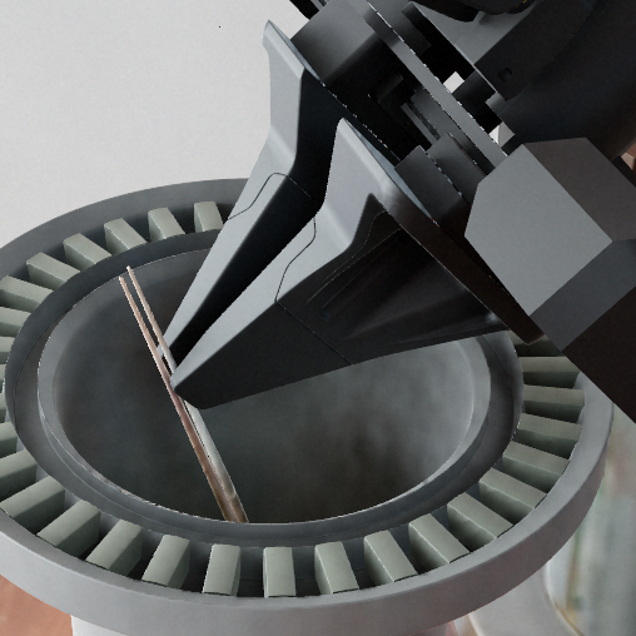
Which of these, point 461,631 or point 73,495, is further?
point 461,631

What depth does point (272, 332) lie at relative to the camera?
35.5 cm

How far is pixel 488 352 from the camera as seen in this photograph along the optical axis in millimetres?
395

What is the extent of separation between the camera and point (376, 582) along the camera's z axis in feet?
1.091

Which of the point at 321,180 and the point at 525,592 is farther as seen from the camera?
the point at 525,592

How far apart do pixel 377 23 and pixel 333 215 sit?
4.5 cm

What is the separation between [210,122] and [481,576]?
719 millimetres

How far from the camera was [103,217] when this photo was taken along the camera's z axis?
1.394 ft

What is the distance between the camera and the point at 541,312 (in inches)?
10.82

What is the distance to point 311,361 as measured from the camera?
0.363 metres

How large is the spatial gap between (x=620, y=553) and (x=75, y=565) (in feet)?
0.743

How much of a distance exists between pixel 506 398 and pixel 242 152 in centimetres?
66.2

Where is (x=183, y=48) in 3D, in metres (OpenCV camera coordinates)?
(-0.080, -0.161, 0.991)

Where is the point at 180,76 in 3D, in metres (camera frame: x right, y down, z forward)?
(-0.083, -0.145, 1.003)

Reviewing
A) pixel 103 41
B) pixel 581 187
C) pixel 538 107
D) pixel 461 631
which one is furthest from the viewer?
pixel 103 41

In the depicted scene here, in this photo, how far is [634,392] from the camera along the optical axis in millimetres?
287

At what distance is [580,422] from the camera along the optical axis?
36.8cm

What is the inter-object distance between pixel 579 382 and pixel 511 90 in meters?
0.085

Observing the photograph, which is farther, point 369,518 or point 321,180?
point 321,180

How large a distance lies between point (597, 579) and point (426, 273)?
0.628 feet

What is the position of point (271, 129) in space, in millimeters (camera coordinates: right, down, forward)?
(-11, -42, 372)

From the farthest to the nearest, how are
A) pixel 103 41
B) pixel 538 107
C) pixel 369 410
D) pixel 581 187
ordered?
pixel 103 41 > pixel 369 410 > pixel 538 107 > pixel 581 187

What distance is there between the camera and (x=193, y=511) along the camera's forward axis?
1.486 ft
